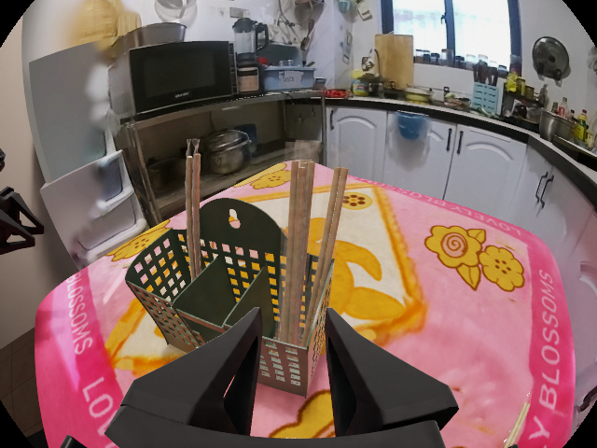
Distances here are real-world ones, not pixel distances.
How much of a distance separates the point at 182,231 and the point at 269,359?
0.158 meters

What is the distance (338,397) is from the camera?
0.079 meters

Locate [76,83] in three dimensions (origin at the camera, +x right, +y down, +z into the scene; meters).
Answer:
(-0.784, -0.497, 0.474)

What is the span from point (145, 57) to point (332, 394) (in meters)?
1.021

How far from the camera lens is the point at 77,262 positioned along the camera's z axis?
0.643 m

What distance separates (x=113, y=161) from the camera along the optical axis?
0.670 meters

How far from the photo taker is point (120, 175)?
0.711 m

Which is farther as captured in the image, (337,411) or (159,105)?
(159,105)

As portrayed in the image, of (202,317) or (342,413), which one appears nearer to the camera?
(342,413)

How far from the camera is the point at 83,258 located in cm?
66.1

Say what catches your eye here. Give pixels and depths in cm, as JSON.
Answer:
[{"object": "dark green utensil basket", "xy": [194, 305], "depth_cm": 19.6}, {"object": "microwave oven", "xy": [203, 78], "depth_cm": 81.3}]

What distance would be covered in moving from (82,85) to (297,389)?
105.4 centimetres

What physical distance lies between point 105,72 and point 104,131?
0.230m

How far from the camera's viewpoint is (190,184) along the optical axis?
0.678 feet

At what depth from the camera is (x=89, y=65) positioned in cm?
48.0

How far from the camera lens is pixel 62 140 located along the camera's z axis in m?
0.513

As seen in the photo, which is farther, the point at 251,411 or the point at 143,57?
the point at 143,57

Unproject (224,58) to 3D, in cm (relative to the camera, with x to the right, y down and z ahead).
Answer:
(-32.5, -72.6, 83.7)
